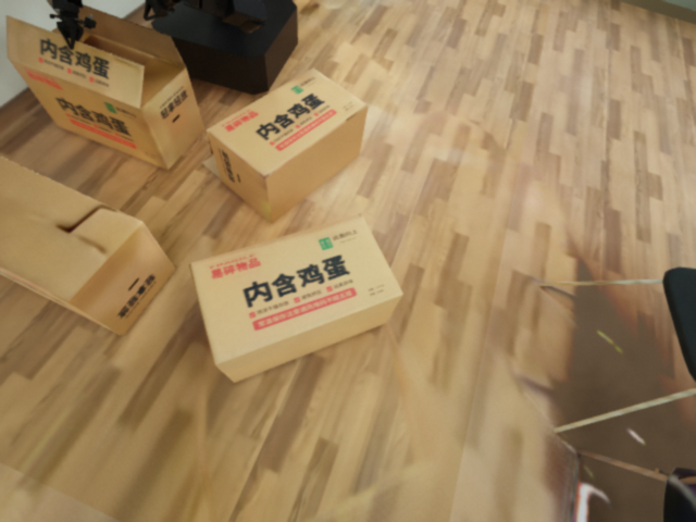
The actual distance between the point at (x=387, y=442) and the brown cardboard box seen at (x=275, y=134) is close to 123 centimetres.
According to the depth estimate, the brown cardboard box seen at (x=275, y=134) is 144 centimetres from the camera.
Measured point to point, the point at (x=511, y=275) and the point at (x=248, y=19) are 155 centimetres apart.
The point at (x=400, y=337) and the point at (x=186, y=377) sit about 80 centimetres from each other.
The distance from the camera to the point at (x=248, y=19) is 142 centimetres.
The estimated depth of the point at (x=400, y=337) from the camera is 141 centimetres.
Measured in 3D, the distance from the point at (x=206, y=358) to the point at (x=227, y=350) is 34 centimetres.
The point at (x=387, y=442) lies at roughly 123 centimetres from the camera.
